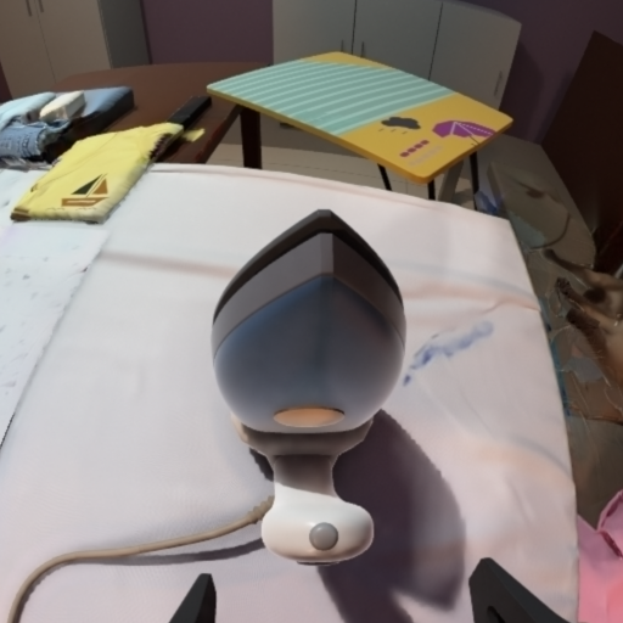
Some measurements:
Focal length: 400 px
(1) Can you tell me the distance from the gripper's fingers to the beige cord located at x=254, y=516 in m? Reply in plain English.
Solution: Distance from the fingertips to the beige cord located at x=254, y=516: 0.108 m.
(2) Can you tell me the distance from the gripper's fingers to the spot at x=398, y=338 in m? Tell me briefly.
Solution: Distance from the fingertips to the spot at x=398, y=338: 0.081 m.
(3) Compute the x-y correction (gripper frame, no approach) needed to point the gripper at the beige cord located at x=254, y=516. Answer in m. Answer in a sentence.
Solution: The gripper should go 0.036 m to the left and 0.064 m down.
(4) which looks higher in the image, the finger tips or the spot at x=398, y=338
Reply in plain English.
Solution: In the image, the spot at x=398, y=338 appears higher than the finger tips.
